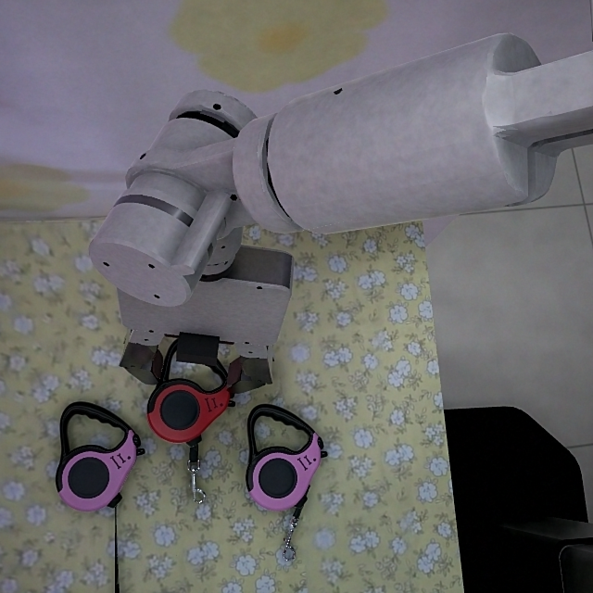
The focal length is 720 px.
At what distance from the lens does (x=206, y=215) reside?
0.41m

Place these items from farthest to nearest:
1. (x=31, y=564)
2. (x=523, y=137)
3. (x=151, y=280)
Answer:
(x=31, y=564) → (x=151, y=280) → (x=523, y=137)

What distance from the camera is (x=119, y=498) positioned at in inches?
33.00

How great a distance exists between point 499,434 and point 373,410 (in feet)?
1.97

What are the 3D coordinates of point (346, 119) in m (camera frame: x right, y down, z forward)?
(0.023, -0.080, 0.325)

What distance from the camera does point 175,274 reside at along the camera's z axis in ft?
1.33

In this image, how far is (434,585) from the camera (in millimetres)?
884

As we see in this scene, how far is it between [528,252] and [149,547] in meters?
1.29

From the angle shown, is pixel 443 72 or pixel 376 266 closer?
pixel 443 72

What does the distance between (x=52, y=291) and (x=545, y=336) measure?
126.9 centimetres

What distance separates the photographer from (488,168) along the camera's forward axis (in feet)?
0.95

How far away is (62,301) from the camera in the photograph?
0.90 metres

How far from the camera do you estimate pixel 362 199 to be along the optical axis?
1.094ft

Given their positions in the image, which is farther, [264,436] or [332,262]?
[332,262]

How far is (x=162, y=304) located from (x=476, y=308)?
1422 mm

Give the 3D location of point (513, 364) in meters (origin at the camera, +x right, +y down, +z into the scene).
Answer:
(0.527, 0.165, 1.746)

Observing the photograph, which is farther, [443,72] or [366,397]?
[366,397]

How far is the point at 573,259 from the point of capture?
1828 mm

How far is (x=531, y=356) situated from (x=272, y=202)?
1.52 meters

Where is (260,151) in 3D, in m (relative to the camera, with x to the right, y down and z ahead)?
(-0.018, -0.074, 0.366)

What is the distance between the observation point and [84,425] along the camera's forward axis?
2.862 feet

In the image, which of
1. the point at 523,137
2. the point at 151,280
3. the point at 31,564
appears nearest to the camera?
the point at 523,137

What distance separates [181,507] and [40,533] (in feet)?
0.54
